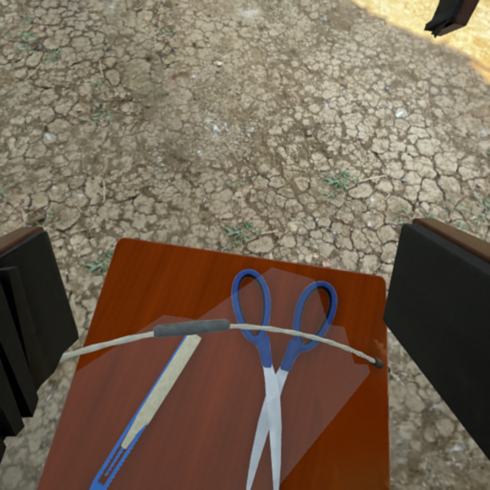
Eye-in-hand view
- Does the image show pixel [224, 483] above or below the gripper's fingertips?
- Pixel [224, 483] appears below the gripper's fingertips in the image.
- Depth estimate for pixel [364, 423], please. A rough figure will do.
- Approximately 0.24 m.
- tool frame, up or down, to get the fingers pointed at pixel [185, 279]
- To aim directly at pixel [185, 279], the end effector must shift, in its own frame, down.
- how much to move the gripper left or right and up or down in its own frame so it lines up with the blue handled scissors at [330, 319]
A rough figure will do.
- The sideways and vertical offset from the gripper's axis to the blue handled scissors at [330, 319] is 0.08 m right and 0.13 m down.
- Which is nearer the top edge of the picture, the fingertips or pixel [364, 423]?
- The fingertips are closer to the top edge than pixel [364, 423].
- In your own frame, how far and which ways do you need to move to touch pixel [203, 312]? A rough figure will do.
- 0.03 m left, 0.13 m down and 0.16 m forward, relative to the hand.
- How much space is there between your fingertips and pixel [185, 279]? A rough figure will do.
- It's 0.22 m.
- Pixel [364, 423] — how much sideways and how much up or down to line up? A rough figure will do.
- Needs 0.10 m right and 0.19 m down to point at pixel [364, 423].
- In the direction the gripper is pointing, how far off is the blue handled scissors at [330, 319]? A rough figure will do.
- It's 0.15 m.
